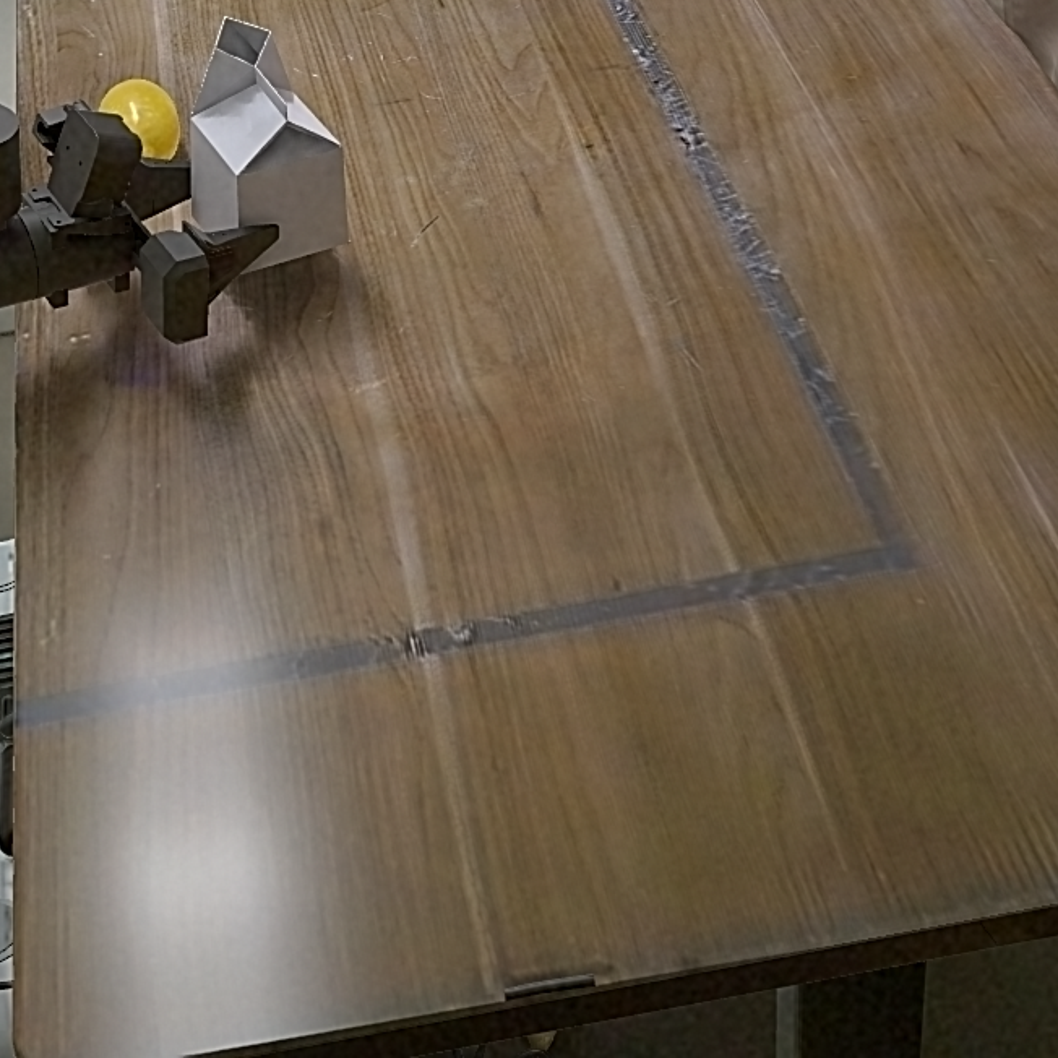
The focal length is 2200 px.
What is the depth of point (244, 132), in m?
1.377
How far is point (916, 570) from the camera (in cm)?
118.6
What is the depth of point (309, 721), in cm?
113.6
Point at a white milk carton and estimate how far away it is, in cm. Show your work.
Position in the image: (286, 179)
Edges: (256, 26), (273, 264)
Size in pixels = sqrt((273 - 256)^2 + (264 - 26)^2) = 239 px
Physical size: about 15.3 cm
Depth = focal length * physical size / size in pixels = 2200 * 15.3 / 239 = 140.8 cm
